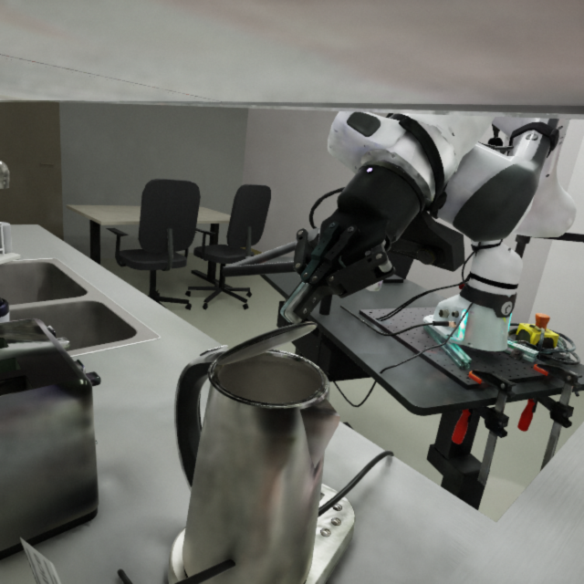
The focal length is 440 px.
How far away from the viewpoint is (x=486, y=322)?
3.456 ft

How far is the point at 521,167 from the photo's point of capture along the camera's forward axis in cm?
48.9

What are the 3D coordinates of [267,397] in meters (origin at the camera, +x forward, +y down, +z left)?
(0.504, 0.121, 0.028)

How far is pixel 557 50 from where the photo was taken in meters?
0.133

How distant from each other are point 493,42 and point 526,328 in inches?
48.72

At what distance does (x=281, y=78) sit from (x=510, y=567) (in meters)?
0.620

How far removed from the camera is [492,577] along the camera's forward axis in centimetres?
53.2

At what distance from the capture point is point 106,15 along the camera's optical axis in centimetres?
16.0

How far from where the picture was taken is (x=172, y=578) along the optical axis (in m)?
0.458

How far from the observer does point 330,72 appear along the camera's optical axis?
211mm

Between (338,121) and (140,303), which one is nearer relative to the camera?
(338,121)

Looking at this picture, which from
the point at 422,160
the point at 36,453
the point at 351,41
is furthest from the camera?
the point at 36,453

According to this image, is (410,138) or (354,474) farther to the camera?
(354,474)

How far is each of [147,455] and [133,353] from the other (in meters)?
0.352

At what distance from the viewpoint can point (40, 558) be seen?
1.075 feet

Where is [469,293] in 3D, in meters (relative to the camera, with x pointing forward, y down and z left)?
(1.074, 0.003, -0.434)

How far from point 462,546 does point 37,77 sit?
71.9 cm
